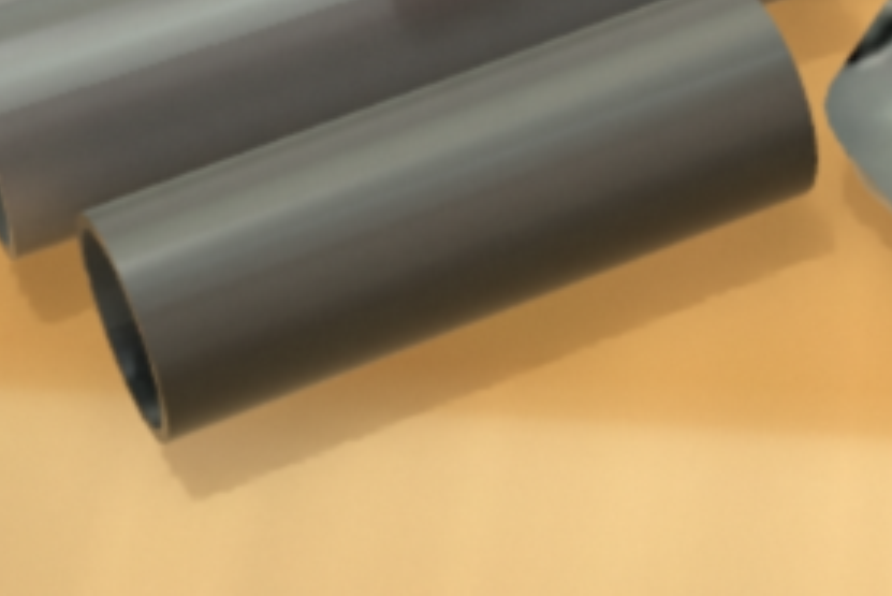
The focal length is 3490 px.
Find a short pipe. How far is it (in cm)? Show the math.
Position in the image: (304, 304)
Opposite edges: (106, 334), (794, 67)
Apparent span = √((794 − 106)² + (334 − 67)²) = 738 px
Real span ≈ 8.3 cm
Depth = focal length × real span / apparent span = 3490 × 8.3 / 738 = 39.3 cm
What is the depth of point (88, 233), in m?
0.385
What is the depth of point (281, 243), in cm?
37.4
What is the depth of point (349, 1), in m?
0.399
